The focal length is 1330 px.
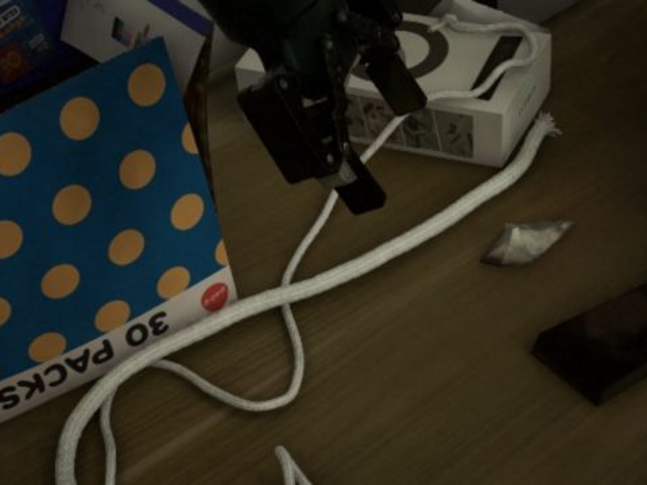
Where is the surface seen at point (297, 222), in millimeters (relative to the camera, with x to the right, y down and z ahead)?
(-21, -15, 1038)

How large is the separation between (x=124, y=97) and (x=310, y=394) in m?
0.238

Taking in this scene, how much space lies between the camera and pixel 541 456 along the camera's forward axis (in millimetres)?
843

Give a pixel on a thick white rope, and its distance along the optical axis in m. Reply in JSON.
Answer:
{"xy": [279, 297], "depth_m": 0.953}

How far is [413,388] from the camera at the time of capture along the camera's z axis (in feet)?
2.943

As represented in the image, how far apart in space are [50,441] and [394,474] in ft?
0.775

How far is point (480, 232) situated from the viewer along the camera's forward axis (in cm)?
100.6

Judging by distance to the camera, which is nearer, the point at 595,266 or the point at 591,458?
the point at 591,458

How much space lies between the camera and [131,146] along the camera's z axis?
0.844 metres

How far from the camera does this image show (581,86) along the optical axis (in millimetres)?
1127

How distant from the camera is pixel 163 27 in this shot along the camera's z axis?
2.846ft

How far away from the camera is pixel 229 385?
36.14 inches

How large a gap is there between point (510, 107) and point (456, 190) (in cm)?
7.7

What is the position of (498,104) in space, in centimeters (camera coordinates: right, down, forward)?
(13.4, -10.6, 102.6)

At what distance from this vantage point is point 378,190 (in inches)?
29.05

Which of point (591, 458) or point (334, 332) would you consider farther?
point (334, 332)

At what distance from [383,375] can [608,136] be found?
305 millimetres
